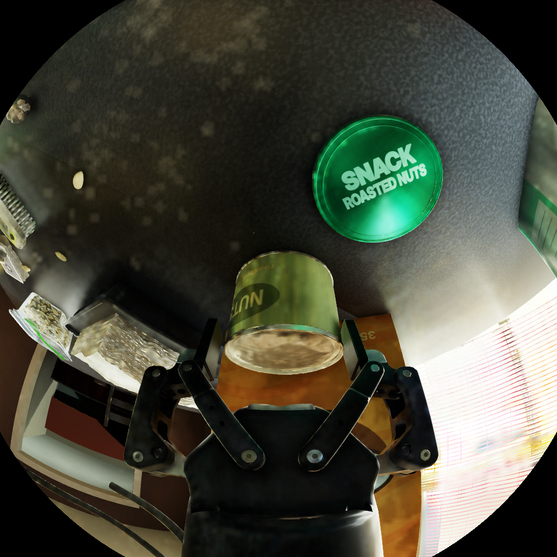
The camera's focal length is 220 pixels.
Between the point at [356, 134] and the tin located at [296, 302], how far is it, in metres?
0.101 metres
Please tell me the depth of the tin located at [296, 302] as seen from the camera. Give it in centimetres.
12.9 centimetres
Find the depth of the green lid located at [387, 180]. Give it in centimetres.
10.9 centimetres
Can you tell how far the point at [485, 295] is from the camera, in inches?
7.9 inches
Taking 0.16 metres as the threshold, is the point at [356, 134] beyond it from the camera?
no
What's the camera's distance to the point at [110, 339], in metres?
0.173 metres
